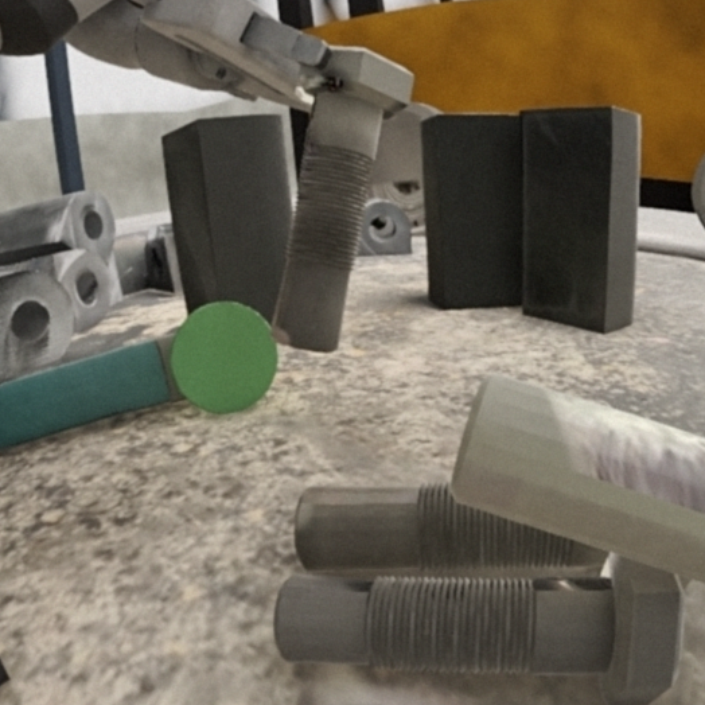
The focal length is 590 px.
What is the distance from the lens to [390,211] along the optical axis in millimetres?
1462

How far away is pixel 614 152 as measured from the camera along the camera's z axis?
26.71 inches

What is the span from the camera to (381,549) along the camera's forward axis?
0.271m

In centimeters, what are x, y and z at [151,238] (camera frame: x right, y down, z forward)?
(-42.6, -25.7, 122.6)

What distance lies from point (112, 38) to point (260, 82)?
0.127m

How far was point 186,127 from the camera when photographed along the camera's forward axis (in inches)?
26.69

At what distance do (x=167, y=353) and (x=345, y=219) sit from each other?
236 millimetres

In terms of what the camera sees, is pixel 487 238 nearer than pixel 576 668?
No

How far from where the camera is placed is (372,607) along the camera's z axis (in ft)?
0.709

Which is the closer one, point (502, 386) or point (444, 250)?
point (502, 386)

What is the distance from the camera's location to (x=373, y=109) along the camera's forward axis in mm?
369

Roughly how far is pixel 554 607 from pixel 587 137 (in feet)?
2.173

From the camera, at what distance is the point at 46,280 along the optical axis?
0.729m

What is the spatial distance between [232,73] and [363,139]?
0.139 meters

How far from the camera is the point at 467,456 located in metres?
0.185

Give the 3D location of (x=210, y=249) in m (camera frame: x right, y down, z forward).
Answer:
(-0.168, -0.128, 0.701)

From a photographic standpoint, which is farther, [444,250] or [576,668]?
[444,250]
